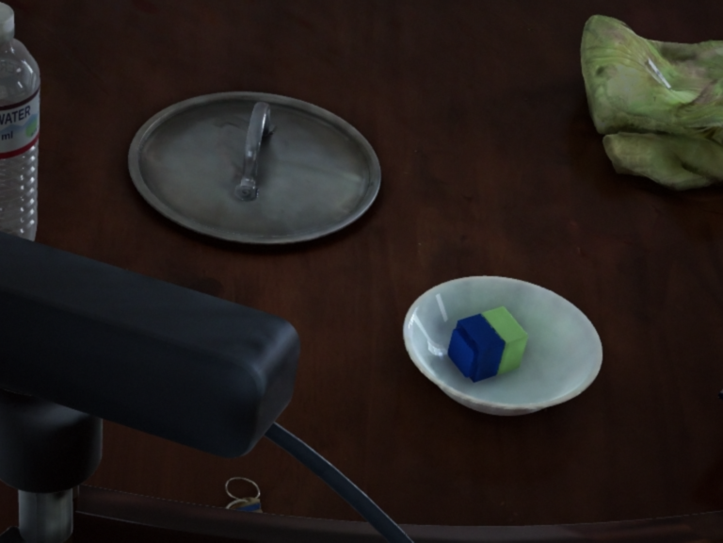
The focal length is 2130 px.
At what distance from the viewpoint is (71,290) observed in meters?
0.57

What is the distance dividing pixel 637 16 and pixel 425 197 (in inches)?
13.79

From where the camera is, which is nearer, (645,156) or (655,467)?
(655,467)

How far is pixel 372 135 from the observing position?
1.68 meters

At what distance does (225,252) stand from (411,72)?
0.29 metres

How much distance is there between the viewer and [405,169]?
165.3 cm

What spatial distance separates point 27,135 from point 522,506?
1.364 feet

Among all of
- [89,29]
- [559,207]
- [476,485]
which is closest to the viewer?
[476,485]

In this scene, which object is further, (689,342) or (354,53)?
(354,53)

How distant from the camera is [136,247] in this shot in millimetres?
1542

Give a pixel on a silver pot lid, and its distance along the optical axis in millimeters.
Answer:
(227, 183), 1595 millimeters

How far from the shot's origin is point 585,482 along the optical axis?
140.3 centimetres

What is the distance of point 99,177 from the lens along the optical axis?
160.2cm

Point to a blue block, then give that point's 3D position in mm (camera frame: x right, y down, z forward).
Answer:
[470,353], at (74, 56, 1445)

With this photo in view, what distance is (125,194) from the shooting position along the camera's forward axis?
1.59 metres

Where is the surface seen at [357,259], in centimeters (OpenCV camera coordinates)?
(-0.3, -0.9, 155.9)

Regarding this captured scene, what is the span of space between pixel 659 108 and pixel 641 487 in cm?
38.9

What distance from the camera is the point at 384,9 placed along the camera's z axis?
1830mm

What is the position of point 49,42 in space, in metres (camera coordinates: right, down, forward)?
(-0.254, -0.186, 1.735)
